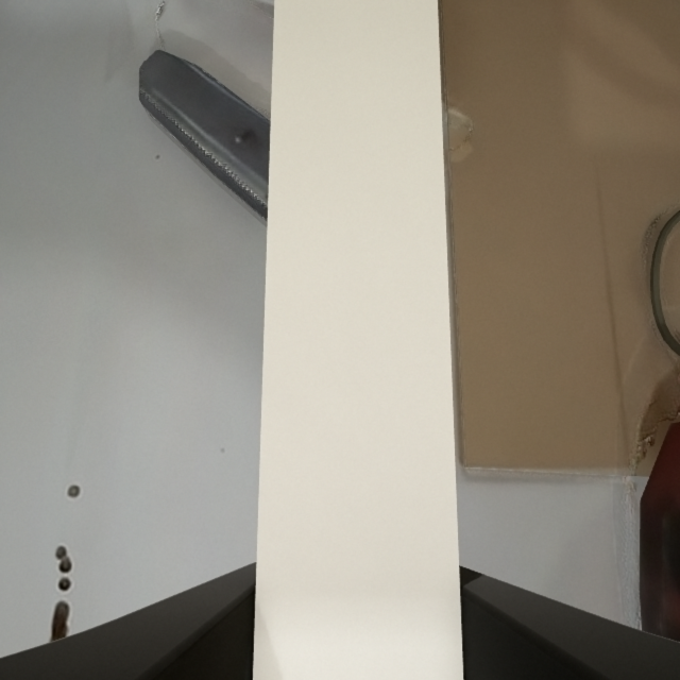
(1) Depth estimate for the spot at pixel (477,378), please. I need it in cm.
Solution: 23.3
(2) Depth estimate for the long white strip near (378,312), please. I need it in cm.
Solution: 5.2
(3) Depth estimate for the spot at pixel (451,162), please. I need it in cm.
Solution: 25.4
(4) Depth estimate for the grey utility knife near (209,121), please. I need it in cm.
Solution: 24.5
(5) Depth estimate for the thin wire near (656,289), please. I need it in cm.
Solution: 23.6
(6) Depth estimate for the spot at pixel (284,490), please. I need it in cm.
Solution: 4.9
